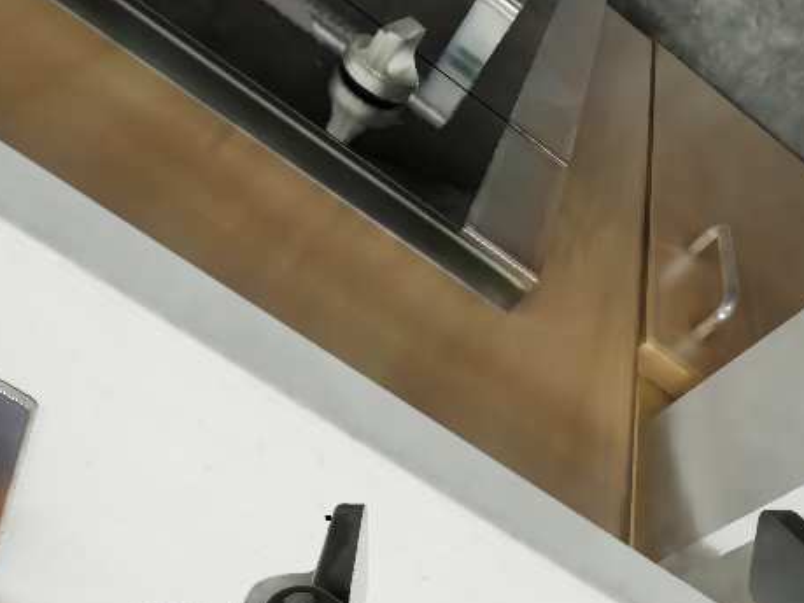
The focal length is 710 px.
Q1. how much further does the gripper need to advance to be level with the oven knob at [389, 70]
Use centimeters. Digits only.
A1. 20.3

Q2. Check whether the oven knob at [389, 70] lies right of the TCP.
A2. nope

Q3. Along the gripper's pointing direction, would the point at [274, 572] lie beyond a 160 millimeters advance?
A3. nope

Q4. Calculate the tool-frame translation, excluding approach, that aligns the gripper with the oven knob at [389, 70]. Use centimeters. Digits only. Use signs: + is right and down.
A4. (-4.7, -12.8)

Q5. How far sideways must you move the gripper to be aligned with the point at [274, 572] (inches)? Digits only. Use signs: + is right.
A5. -3.6

